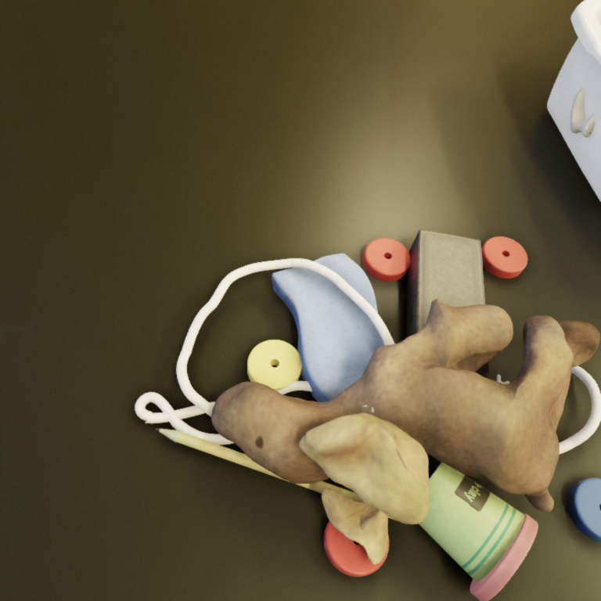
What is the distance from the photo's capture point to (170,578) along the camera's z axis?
0.922 feet

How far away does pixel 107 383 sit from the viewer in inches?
13.23

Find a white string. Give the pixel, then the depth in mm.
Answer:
(294, 263), 366 mm

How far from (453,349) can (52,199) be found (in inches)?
13.05

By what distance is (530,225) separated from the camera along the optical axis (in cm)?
44.9

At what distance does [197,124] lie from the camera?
0.475 metres

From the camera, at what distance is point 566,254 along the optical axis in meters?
0.435

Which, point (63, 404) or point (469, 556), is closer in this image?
point (469, 556)

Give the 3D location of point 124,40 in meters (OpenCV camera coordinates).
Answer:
(-0.185, -0.272, 0.532)

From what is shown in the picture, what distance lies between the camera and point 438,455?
29.3 cm

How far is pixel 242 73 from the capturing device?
20.54 inches

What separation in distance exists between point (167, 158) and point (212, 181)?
0.048 metres

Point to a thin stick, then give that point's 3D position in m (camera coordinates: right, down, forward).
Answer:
(186, 440), at (-0.070, 0.086, 0.314)

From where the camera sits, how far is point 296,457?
0.273m

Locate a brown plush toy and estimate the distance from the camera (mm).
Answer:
(446, 392), 275 mm

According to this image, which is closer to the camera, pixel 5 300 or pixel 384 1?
pixel 5 300

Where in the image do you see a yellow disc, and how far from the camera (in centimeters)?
(276, 356), 34.6 centimeters

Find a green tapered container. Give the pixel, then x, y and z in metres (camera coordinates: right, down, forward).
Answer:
(488, 522), at (0.100, 0.118, 0.271)

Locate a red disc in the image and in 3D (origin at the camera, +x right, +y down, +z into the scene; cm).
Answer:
(381, 251), at (6.4, -3.9, 40.3)

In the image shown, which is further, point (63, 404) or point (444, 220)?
point (444, 220)

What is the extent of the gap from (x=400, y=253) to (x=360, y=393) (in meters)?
0.154

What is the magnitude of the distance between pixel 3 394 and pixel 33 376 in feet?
0.064

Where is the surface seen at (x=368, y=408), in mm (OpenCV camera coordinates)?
(38, 60, 280)
